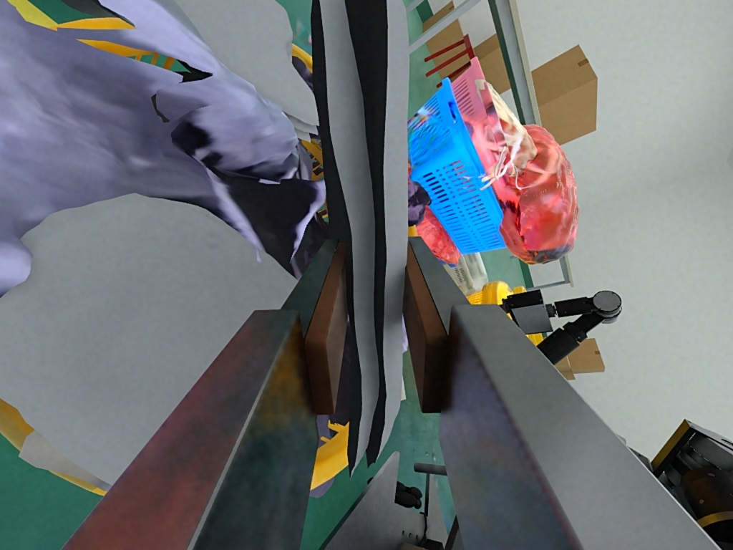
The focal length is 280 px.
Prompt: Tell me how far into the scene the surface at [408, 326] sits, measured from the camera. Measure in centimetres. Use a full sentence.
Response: The distance between the lens and the surface at [408, 326] is 6.0 cm.

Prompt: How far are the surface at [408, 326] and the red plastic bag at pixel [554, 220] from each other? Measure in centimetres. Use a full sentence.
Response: The segment joining the surface at [408, 326] and the red plastic bag at pixel [554, 220] has a length of 84.0 cm.

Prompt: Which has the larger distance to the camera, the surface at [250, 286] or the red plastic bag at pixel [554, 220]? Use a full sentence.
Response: Between the surface at [250, 286] and the red plastic bag at pixel [554, 220], the more distant from the lens is the red plastic bag at pixel [554, 220].

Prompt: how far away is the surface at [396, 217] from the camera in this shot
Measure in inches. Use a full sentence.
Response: The z-distance from the camera to the surface at [396, 217] is 2.2 in.

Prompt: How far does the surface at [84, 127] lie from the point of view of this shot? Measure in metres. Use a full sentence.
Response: The range from the camera to the surface at [84, 127] is 0.146 m.

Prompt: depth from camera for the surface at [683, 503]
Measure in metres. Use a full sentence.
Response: From the lens, the surface at [683, 503] is about 0.521 m away.

